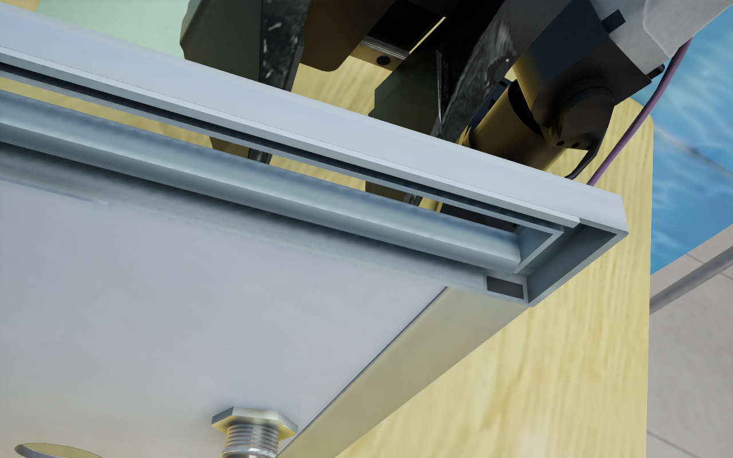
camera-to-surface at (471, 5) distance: 217 millimetres.
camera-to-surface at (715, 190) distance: 723 millimetres.
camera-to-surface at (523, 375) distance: 426 millimetres.
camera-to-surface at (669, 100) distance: 661 millimetres.
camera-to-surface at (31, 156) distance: 102 millimetres.
